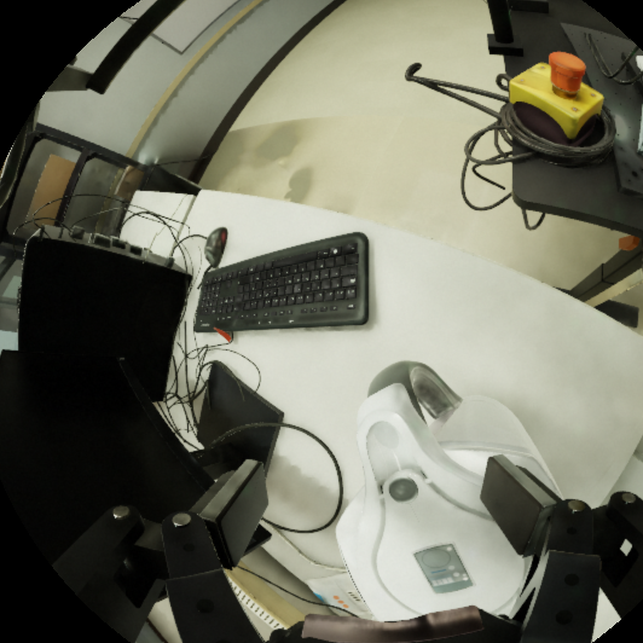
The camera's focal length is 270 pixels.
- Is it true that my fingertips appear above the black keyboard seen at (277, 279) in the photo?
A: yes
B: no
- B
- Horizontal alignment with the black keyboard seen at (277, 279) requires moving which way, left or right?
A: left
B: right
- A
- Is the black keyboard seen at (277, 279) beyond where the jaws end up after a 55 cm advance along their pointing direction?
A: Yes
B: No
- B
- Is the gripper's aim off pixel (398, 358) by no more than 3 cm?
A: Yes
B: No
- B
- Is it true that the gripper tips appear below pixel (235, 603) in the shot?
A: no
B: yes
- A
